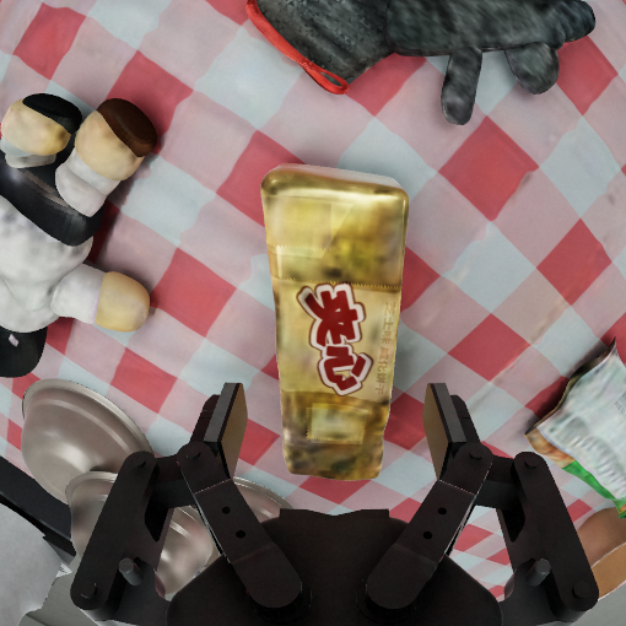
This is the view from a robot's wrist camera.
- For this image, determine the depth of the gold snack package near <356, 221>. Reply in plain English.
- The gold snack package near <356, 221> appears at a camera distance of 15.5 centimetres.
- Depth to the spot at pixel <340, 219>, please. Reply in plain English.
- The estimated depth of the spot at pixel <340, 219> from the camera is 15.5 centimetres.
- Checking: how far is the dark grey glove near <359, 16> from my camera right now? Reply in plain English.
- The range from the camera to the dark grey glove near <359, 16> is 14.2 centimetres.
